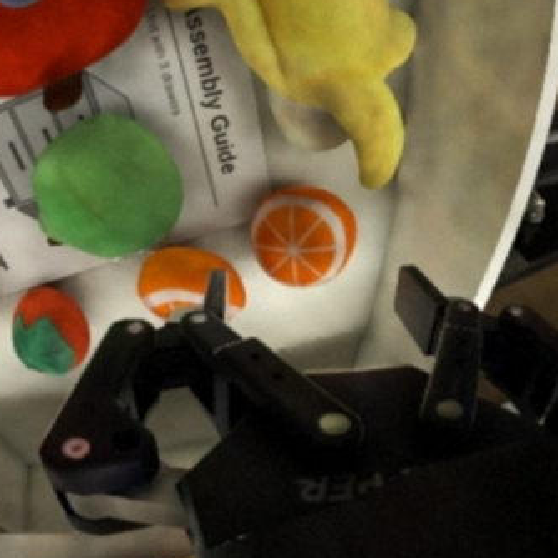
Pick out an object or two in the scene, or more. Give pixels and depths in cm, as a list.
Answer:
- banana (309, 19): 11.8 cm
- orange half plush (299, 241): 20.4 cm
- green fruit plush (116, 179): 13.8 cm

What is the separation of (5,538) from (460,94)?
14.06 inches

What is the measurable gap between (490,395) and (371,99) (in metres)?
0.257

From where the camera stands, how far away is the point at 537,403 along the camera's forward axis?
109 mm

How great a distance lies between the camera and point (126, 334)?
0.109m

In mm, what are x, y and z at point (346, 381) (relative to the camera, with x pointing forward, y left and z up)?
(100, -17, -26)

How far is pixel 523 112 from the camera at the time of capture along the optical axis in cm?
14.6

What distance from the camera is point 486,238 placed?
193 millimetres

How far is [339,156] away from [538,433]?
0.625 feet

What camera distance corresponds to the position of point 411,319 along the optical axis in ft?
0.514

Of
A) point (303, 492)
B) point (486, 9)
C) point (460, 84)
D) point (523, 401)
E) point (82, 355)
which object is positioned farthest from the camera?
point (82, 355)

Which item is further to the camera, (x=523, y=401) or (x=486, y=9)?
(x=486, y=9)

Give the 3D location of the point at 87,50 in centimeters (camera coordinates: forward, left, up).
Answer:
(9.6, 5.4, 6.5)

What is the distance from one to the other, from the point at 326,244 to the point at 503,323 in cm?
10.2

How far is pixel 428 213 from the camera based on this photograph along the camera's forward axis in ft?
0.779

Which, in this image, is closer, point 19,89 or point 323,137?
point 19,89

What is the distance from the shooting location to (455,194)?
209 millimetres

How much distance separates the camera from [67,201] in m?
0.131
